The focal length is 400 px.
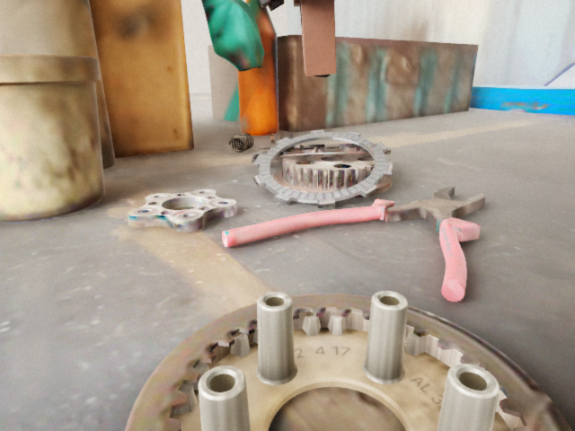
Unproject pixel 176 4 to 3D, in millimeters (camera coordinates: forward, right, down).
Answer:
(464, -130, -247)

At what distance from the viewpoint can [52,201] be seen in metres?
0.279

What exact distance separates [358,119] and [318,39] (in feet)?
1.389

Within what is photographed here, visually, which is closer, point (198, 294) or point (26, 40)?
point (198, 294)

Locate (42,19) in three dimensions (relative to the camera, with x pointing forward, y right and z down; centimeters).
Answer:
(35.2, -21.7, -17.4)

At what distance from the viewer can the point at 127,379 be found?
13.4 centimetres

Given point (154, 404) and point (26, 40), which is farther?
point (26, 40)

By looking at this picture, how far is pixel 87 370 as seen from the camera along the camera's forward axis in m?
0.139

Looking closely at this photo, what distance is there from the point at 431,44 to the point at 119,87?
64.0 centimetres

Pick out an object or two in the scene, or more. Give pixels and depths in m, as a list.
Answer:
- pink handled pliers (450, 237): 0.219 m
- silver star shaped plate (182, 219): 0.254 m
- grey friction plate (368, 189): 0.303 m
- small coil spring (238, 140): 0.520 m

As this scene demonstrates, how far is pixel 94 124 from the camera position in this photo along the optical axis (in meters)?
0.299

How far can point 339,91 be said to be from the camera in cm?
69.6

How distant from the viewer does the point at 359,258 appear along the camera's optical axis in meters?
0.219

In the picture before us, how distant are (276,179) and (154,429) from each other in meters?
0.275

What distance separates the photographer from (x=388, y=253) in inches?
8.81

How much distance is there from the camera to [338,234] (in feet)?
0.821

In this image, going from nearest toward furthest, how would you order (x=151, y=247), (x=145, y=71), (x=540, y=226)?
(x=151, y=247)
(x=540, y=226)
(x=145, y=71)

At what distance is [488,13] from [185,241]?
1394 mm
